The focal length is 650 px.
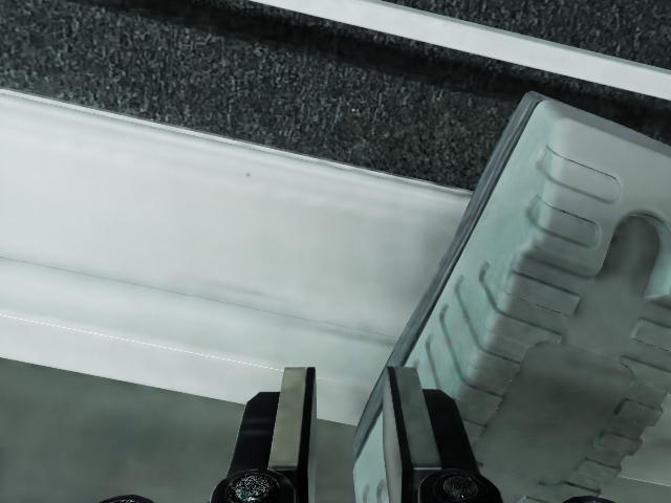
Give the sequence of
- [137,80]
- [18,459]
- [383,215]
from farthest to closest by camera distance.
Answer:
1. [137,80]
2. [18,459]
3. [383,215]

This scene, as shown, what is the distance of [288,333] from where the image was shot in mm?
241

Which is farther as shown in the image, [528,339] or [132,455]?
[132,455]

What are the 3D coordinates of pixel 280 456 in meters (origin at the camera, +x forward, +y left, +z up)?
(0.105, 0.009, -0.033)

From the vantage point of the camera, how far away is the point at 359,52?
2.800 feet

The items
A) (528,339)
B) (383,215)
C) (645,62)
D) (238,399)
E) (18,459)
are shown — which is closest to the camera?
(528,339)

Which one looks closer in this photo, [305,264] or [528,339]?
[528,339]

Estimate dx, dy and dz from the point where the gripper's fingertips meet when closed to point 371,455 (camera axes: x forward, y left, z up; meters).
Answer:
(0.068, -0.009, -0.032)

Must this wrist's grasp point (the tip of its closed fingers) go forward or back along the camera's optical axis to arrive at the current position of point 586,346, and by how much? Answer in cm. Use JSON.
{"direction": "forward", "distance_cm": 1.8}

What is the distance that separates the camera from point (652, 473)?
24.7cm

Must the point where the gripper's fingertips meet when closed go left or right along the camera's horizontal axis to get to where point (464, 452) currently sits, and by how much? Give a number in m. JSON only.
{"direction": "right", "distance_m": 0.019}

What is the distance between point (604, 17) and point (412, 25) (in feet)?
1.080

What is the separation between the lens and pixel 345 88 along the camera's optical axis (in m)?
0.884

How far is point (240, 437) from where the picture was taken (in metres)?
0.117

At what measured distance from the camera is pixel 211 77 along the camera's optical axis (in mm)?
887

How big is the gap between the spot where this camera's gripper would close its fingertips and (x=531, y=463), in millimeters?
64

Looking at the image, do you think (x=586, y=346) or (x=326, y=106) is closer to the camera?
(x=586, y=346)

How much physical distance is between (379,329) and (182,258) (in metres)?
0.079

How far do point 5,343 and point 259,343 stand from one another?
89 mm

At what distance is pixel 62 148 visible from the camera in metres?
0.210

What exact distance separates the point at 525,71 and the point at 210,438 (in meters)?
0.613

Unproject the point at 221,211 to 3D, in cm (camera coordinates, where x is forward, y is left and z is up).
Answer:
(22.1, 3.9, 1.4)

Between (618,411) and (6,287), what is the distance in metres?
0.201

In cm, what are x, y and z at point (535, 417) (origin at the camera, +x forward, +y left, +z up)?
(16.5, -5.1, -4.2)

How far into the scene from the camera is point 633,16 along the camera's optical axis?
80.2 cm

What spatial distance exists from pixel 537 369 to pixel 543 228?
3.6cm

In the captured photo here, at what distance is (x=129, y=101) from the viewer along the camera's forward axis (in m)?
0.917
